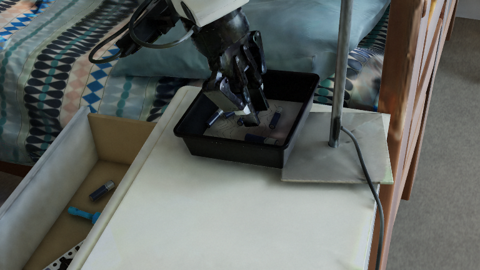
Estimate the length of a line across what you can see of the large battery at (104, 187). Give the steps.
Real span ≈ 5.1 cm
Endpoints: (90, 199), (113, 181)
Apparent span = √((113 - 90)² + (199 - 181)²) = 29 px
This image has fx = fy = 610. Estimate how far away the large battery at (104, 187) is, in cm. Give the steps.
Distance = focal length · real span / apparent span = 610 · 5.1 / 29 = 107.3 cm
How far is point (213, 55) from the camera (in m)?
0.738
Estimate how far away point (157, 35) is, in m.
0.760
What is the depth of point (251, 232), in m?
0.767
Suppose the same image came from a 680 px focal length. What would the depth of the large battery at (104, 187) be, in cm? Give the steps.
Distance = focal length · real span / apparent span = 680 · 5.1 / 29 = 119.6 cm
